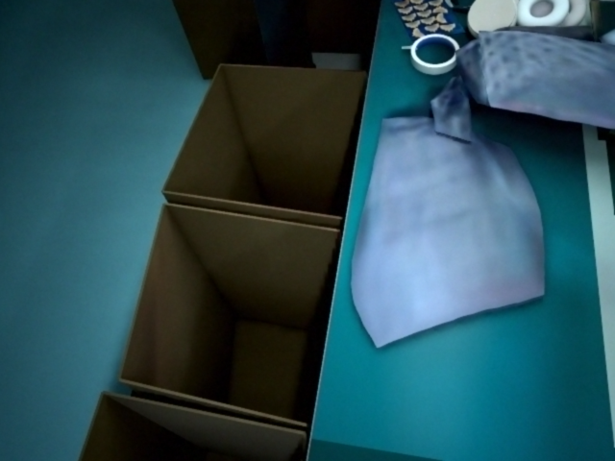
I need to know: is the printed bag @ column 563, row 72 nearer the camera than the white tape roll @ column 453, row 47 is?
yes

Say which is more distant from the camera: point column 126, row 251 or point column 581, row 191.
point column 126, row 251

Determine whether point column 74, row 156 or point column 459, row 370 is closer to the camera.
point column 459, row 370

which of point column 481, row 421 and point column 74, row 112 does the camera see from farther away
point column 74, row 112

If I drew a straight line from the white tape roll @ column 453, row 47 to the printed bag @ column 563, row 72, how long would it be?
24.7 cm

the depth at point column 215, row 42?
202.4 cm

